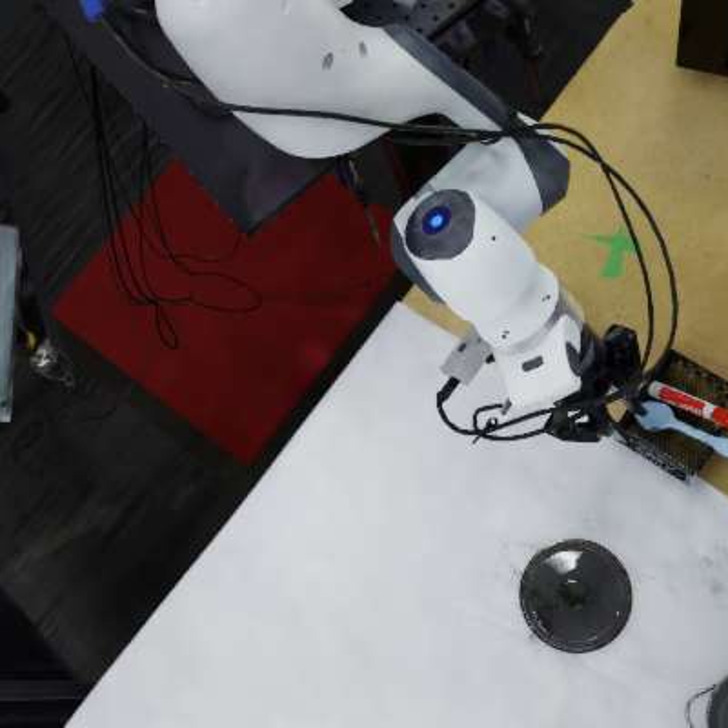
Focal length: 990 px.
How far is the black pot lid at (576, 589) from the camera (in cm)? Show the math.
Real span: about 12.3 cm
Endpoints: (576, 538), (576, 653)
Span in the image = 653 - 538 = 115 px
Distance = focal length * real span / span in the image = 990 * 12.3 / 115 = 105.9 cm
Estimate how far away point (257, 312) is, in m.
2.095
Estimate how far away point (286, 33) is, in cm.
67.3
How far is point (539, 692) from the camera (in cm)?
107.7
